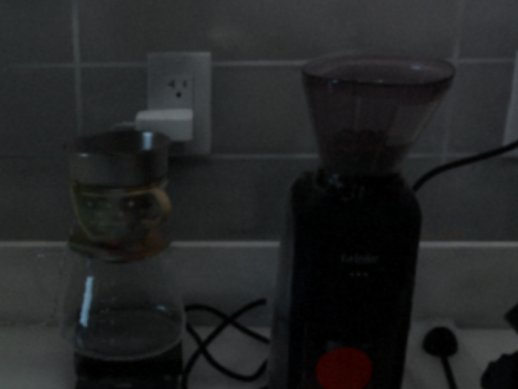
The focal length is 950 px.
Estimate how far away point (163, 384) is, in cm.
97.6
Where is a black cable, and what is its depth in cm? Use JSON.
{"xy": [183, 381], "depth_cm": 96.5}
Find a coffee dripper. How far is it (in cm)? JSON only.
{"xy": [124, 156], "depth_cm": 91.2}
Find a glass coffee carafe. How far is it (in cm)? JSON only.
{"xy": [126, 319], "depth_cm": 97.1}
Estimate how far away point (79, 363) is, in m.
0.990
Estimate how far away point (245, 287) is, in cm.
111.2
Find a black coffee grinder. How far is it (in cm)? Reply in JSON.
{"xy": [341, 223], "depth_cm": 84.4}
